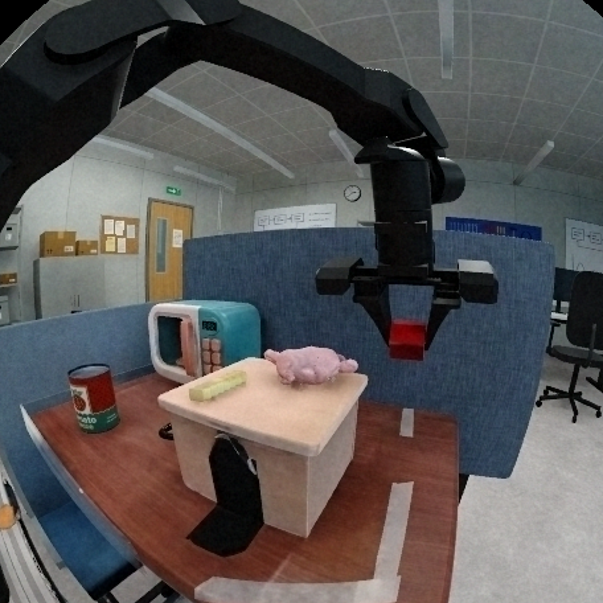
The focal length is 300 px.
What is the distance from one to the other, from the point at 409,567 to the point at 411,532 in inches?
1.60

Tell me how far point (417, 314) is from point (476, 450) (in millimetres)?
259

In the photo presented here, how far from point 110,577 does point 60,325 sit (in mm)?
449

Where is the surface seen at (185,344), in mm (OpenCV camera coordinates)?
(-199, 70, 480)

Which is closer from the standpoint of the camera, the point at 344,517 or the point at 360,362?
the point at 344,517

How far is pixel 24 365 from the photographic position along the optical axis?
357 mm

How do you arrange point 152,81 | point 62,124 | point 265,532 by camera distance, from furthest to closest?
point 265,532
point 152,81
point 62,124

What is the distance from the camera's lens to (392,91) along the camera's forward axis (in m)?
0.199

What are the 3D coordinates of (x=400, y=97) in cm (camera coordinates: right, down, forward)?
(8.1, -17.9, 20.6)

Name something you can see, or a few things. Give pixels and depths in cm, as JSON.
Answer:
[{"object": "light wooden box", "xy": [304, 435], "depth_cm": 17.7}, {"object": "pink toy", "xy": [323, 365], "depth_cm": 26.4}]

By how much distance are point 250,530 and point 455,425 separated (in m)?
0.332

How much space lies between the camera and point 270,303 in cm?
55.6

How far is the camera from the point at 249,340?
1.690 feet

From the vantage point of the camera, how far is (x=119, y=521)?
0.577 feet

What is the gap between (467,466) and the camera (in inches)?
15.74

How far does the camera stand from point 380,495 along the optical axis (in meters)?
0.238

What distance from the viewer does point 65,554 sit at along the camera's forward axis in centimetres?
23.3

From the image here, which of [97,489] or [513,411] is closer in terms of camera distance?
[97,489]
